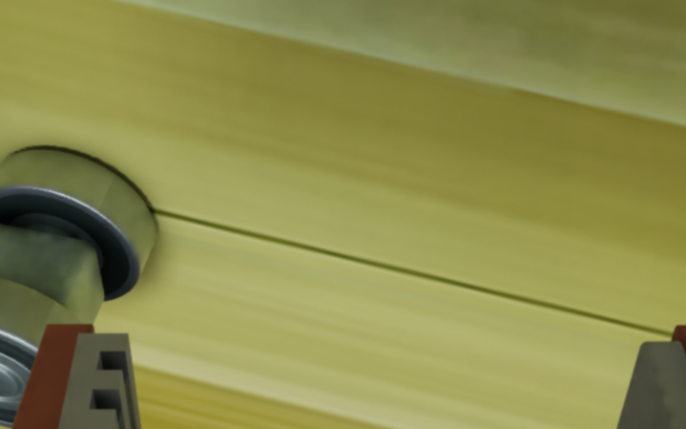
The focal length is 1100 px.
What's the depth of pixel (135, 315) in this frame? Say it as you would aloud.
two hundred forty-four millimetres
What is the depth value of pixel (366, 246)? Say it as you would aloud.
two hundred ten millimetres
What's the range from the camera to pixel (550, 168)? Say it as you would aloud.
one hundred eighty-five millimetres
